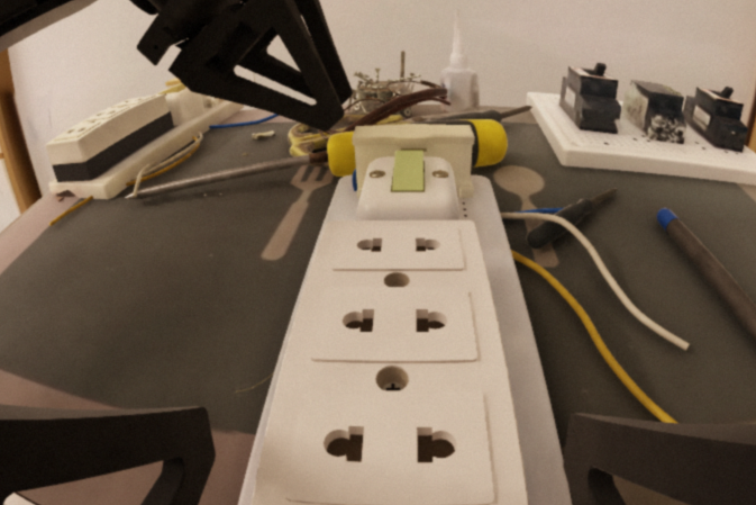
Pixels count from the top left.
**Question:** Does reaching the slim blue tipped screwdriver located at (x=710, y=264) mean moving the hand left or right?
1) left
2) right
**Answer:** 2)

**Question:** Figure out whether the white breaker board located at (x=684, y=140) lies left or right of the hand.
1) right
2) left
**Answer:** 1)

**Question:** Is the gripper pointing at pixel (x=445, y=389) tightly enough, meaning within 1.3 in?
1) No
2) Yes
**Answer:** 2)

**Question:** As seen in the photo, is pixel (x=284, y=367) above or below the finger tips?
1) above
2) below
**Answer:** 1)

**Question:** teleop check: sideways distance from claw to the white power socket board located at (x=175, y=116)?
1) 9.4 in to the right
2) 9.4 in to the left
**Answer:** 2)

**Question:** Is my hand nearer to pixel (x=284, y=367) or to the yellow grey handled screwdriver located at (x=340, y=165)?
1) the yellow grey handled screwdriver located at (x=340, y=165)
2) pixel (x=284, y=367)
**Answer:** 2)

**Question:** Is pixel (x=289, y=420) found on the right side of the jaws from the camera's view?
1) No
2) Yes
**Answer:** 1)

